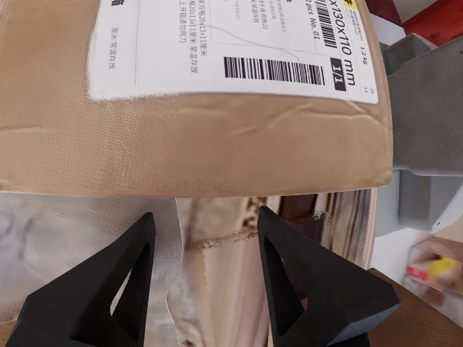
Camera-to-point (168, 210) range, in cm? Tell me briefly.
It's roughly 12.8 centimeters from the lens.
Q: how far are the fingertips from point (56, 4), in cm? Tell me briefly.
12.7 centimeters in a straight line.
In the photo, does point (168, 210) appear to the left of the hand? Reply YES or NO.
YES.
